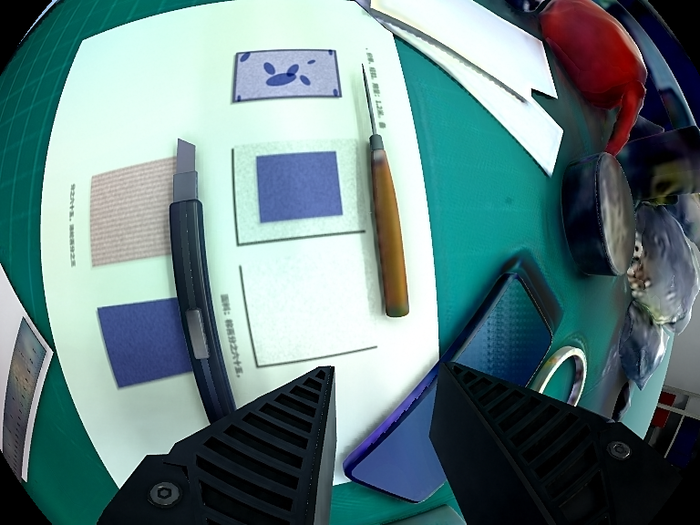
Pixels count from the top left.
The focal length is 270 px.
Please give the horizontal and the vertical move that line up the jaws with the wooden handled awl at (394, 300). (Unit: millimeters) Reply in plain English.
Move 9 millimetres to the right and 20 millimetres up.

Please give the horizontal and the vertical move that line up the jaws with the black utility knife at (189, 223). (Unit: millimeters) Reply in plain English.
Move 76 millimetres to the left and 54 millimetres up.

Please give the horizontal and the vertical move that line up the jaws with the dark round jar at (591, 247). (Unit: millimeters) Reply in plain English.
Move 171 millimetres to the right and 45 millimetres up.

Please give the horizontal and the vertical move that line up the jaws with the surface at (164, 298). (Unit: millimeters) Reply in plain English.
Move 93 millimetres to the left and 22 millimetres up.

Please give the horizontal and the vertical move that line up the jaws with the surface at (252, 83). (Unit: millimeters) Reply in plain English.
Move 59 millimetres to the left and 126 millimetres up.

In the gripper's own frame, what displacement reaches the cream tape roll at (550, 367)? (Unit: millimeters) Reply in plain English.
The hand-frame displacement from the fingertips to the cream tape roll at (550, 367) is 141 millimetres to the right, 46 millimetres down and 84 millimetres forward.

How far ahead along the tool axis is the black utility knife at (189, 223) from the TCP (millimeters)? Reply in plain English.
33 millimetres from the fingertips.

